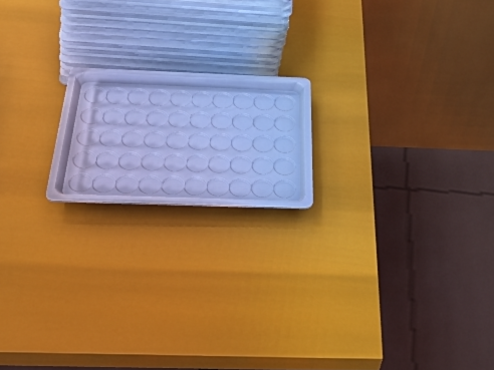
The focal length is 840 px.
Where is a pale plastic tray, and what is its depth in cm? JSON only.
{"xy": [140, 143], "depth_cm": 48.8}
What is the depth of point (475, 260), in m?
1.133
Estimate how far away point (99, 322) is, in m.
0.439
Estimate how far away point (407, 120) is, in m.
1.181
